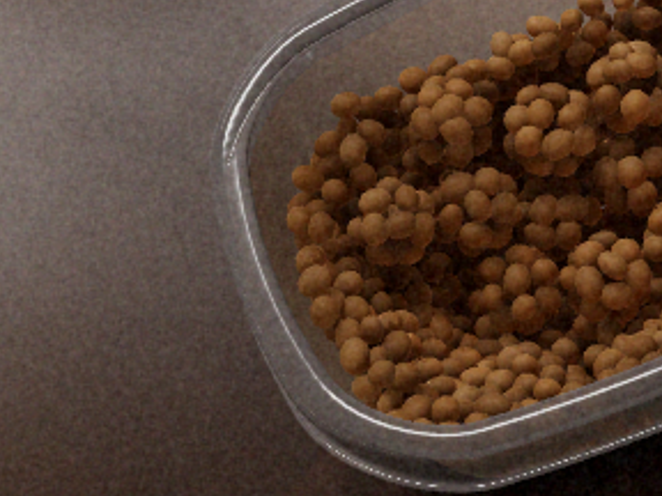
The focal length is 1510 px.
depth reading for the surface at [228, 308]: 402 mm
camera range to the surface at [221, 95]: 432 mm
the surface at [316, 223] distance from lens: 347 mm
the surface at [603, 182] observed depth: 356 mm
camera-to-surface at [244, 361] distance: 394 mm
